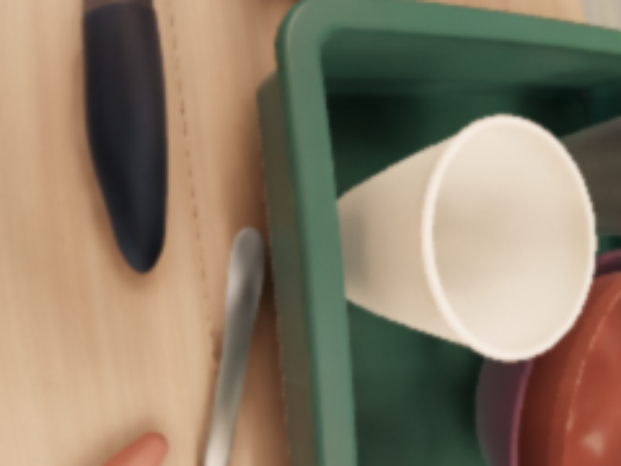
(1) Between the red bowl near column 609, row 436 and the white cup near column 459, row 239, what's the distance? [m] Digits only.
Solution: 0.164
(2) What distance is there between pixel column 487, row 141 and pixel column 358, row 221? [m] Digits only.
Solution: 0.061
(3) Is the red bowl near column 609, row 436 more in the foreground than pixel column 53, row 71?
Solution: No.
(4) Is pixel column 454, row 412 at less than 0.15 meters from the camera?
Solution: No.
